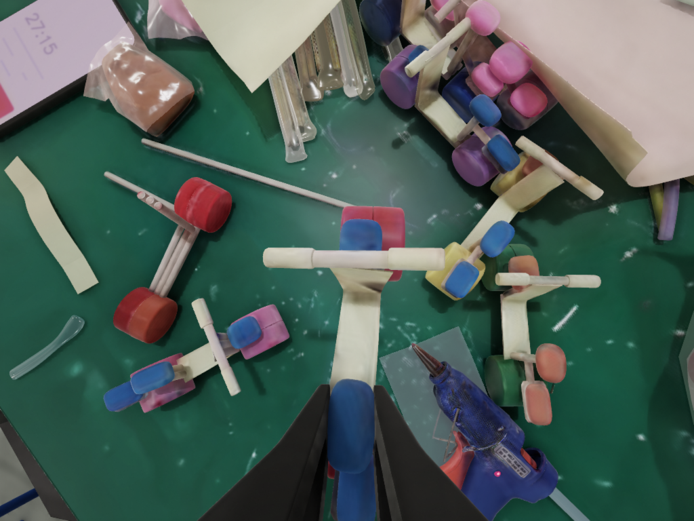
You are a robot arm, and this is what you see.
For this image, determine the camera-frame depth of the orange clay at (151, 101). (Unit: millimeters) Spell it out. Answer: Two hundred thirty-five millimetres.
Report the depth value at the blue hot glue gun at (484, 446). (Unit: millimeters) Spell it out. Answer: Two hundred twelve millimetres.
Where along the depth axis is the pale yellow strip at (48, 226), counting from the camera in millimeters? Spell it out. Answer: Two hundred forty-six millimetres.
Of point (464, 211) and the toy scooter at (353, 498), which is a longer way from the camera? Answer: Point (464, 211).
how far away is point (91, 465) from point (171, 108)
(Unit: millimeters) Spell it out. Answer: Two hundred sixty-three millimetres.
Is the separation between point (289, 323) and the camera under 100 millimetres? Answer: No.
